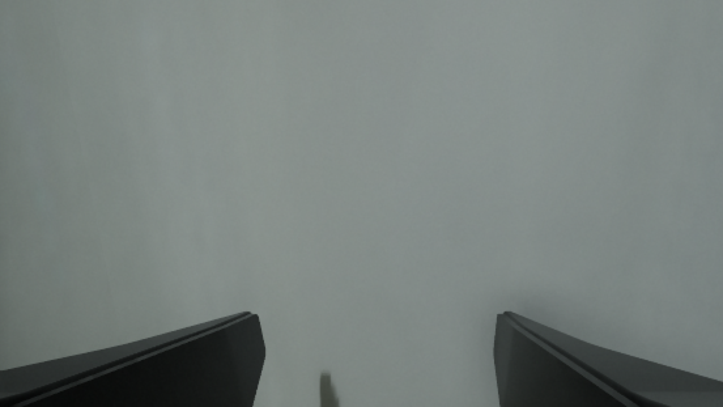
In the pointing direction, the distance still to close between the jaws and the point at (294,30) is 4.1 centimeters.
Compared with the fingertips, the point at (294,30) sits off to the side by 1.8 centimeters left.
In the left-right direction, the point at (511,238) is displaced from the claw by 2.4 centimeters right.
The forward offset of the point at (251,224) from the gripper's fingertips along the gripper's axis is 4.2 centimeters.
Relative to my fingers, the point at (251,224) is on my left.
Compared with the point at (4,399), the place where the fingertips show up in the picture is higher.
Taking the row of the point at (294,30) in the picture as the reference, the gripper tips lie below it.
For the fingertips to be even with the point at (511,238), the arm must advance 0.5 centimeters.
